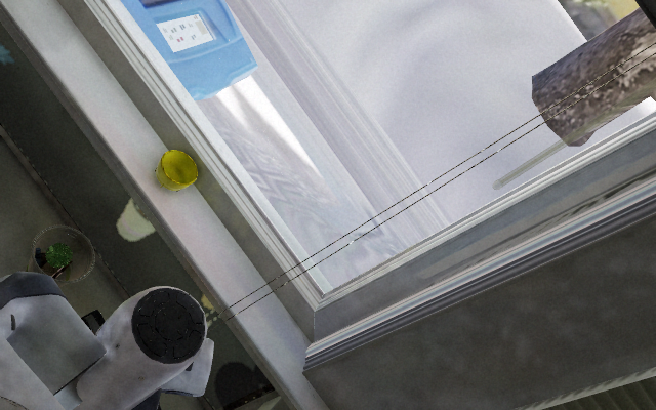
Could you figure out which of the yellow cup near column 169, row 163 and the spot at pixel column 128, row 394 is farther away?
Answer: the yellow cup near column 169, row 163
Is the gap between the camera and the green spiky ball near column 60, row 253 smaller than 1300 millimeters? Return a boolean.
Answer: true
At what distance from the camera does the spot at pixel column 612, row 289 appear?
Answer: 668 millimeters
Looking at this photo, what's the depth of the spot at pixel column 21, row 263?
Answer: 1078 millimeters
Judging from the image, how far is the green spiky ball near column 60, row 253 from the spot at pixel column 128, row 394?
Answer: 515 millimeters
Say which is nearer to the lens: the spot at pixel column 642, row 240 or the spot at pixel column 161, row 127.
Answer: the spot at pixel column 642, row 240
